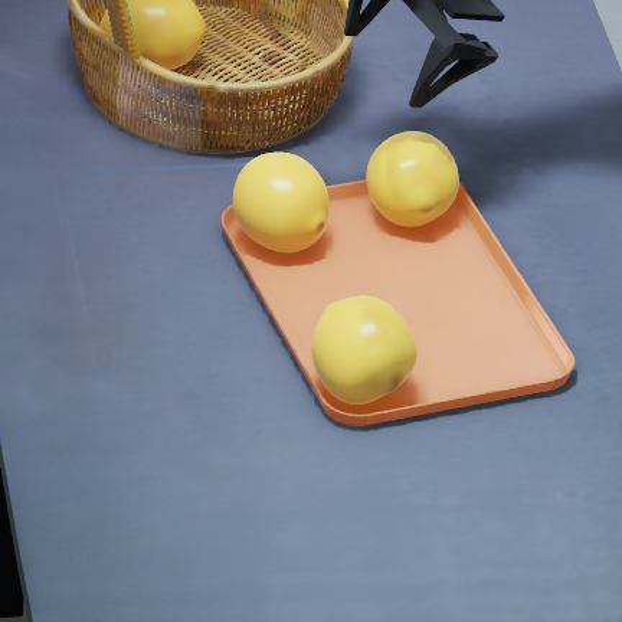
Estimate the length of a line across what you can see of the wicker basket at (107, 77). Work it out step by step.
Physical size ≈ 22.6 cm
Endpoints: (82, 77), (345, 77)
Size in pixels = 345 - 82 = 263 px
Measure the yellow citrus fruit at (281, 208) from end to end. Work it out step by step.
Physical size ≈ 8.1 cm
Endpoints: (281, 152), (281, 251)
Size in pixels = 251 - 152 = 99 px
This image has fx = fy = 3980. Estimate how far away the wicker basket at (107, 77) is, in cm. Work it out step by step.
Distance from the camera = focal length · physical size / size in pixels = 3980 · 22.6 / 263 = 342.0 cm
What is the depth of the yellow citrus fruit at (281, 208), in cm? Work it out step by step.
Distance from the camera = focal length · physical size / size in pixels = 3980 · 8.1 / 99 = 325.6 cm
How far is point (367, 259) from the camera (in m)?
3.29
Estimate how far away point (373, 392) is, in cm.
310.4
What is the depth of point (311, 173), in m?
3.26
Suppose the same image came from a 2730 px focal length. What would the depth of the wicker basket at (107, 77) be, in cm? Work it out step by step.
Distance from the camera = focal length · physical size / size in pixels = 2730 · 22.6 / 263 = 234.6 cm
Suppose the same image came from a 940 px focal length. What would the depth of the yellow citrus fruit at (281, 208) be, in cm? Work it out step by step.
Distance from the camera = focal length · physical size / size in pixels = 940 · 8.1 / 99 = 76.9 cm
